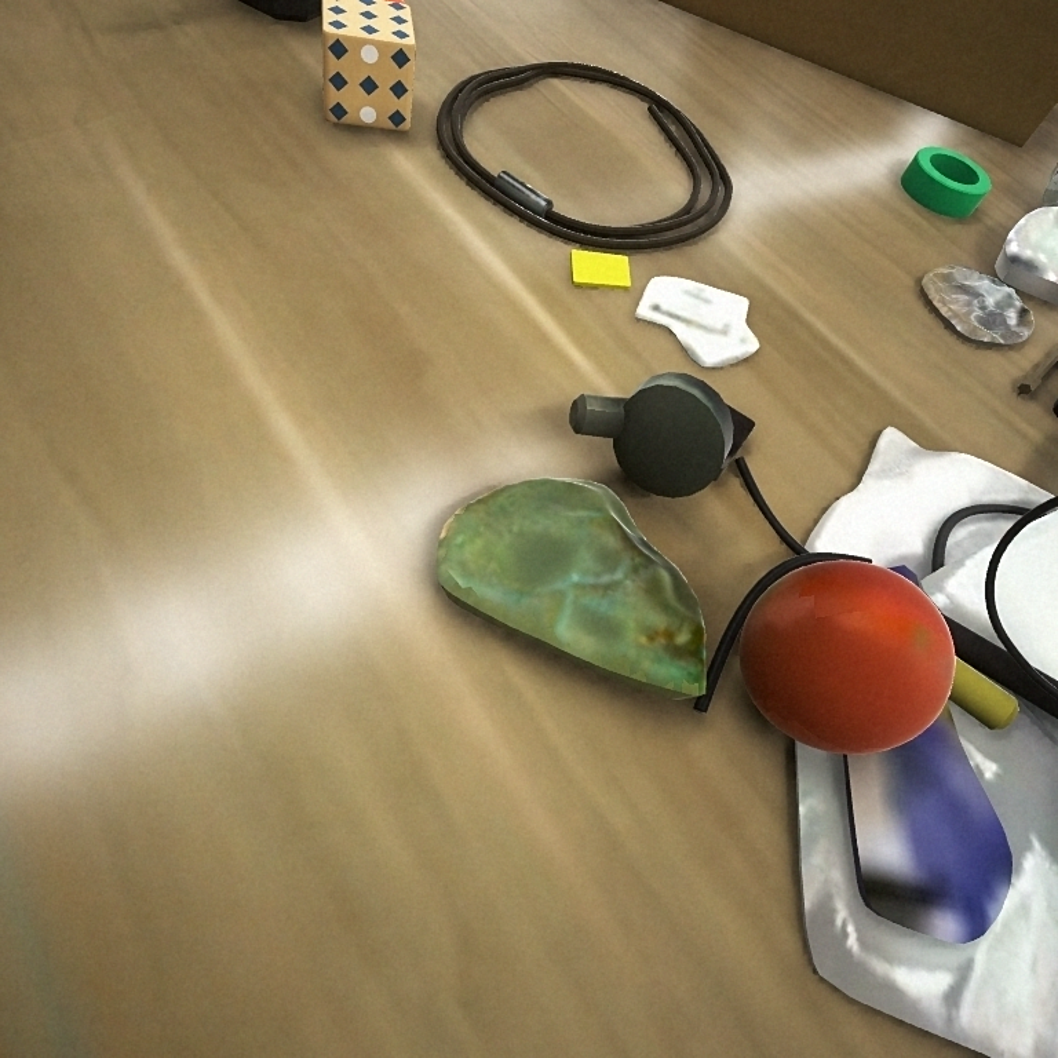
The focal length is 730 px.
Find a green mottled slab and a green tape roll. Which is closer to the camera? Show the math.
Green mottled slab: pixel (525, 557), depth ≈ 30.1 cm
Green tape roll: pixel (948, 171), depth ≈ 61.2 cm
Comparison: 30.1 < 61.2
Closer to the camera: green mottled slab
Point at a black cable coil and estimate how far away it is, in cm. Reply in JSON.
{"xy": [521, 207], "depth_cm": 46.4}
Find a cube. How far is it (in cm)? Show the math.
Pixel: (356, 59)
Edges: (322, 65), (414, 65)
Span in the image = 414 − 322 = 92 px
True span ≈ 5.7 cm
Distance from the camera = focal length × true span ÷ span in the image = 730 × 5.7 ÷ 92 = 45.2 cm
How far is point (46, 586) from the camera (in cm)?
27.5
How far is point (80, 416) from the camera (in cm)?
31.9
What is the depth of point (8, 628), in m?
0.264
